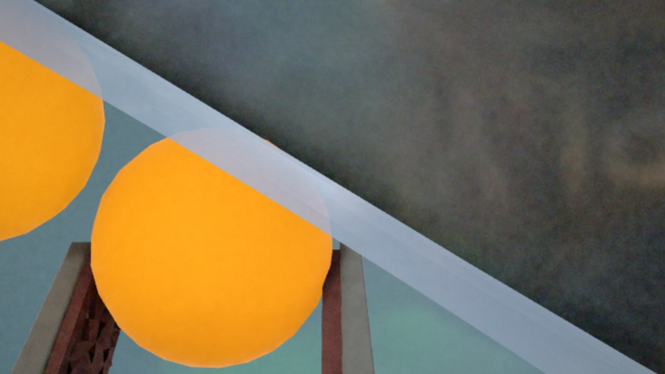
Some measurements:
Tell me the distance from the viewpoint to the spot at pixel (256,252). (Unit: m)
Somewhere near 0.101 m.
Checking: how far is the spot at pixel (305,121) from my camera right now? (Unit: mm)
Approximately 160 mm.
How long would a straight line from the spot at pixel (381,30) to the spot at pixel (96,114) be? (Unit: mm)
Best guess: 72 mm.
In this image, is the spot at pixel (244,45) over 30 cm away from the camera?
No
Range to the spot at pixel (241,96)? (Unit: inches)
It's about 6.1 in away.
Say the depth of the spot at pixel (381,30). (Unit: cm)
About 15.8 cm.
